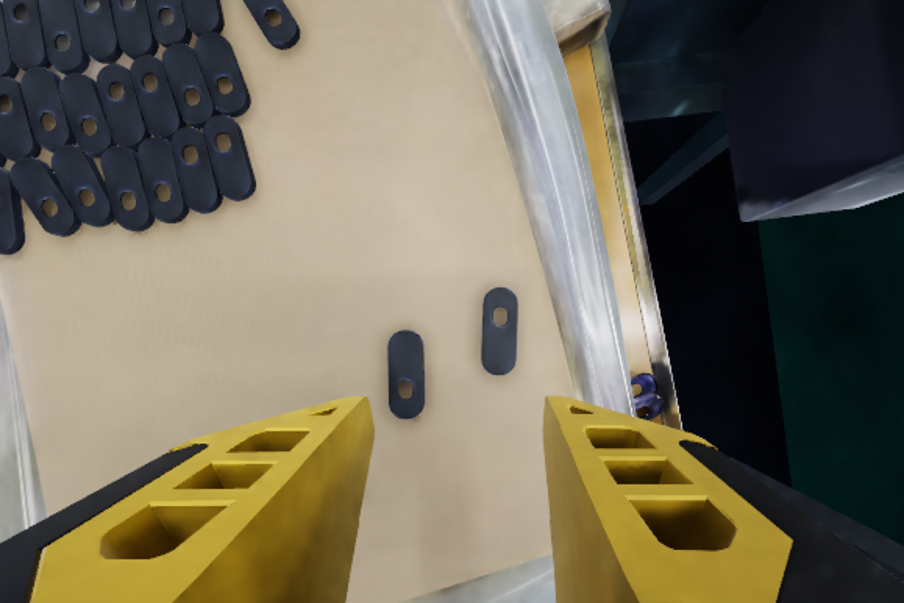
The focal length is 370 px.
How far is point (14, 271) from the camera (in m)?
0.209
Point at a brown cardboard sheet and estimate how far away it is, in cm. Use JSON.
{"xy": [386, 91], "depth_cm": 21.5}
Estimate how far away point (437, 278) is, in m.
0.211
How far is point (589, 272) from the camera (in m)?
0.197
